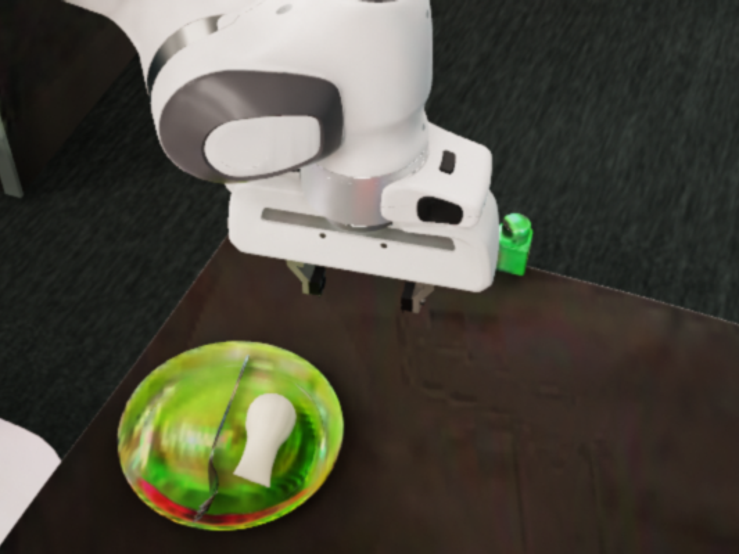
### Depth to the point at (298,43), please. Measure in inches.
About 24 in

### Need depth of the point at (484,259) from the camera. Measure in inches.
About 30 in

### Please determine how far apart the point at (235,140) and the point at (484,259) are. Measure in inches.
About 8 in

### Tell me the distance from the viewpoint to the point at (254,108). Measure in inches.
About 24 in

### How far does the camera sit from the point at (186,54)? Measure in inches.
About 25 in

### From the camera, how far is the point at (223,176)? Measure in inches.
About 25 in

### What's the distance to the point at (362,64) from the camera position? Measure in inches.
About 25 in

